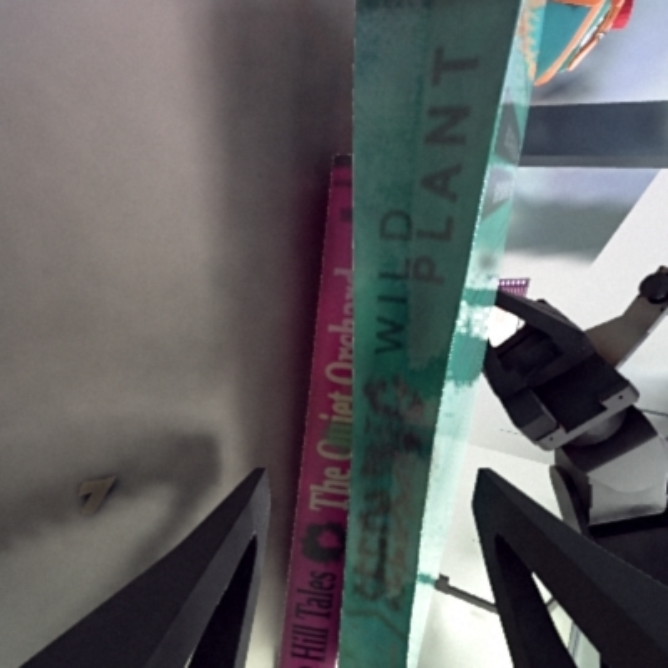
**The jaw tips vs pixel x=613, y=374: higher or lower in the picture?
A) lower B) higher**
A

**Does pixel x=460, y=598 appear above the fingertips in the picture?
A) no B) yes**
A

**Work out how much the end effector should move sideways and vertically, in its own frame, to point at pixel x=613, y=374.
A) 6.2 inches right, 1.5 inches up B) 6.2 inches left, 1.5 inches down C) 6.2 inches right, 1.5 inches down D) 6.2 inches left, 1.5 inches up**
C

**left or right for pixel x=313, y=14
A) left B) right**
A

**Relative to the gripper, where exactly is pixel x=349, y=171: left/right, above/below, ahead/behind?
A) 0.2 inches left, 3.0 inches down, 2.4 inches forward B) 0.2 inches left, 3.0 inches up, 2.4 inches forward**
B

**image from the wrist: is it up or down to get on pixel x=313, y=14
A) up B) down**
A

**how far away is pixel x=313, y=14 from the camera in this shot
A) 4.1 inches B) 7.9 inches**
A

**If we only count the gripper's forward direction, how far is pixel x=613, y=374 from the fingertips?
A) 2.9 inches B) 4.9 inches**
B

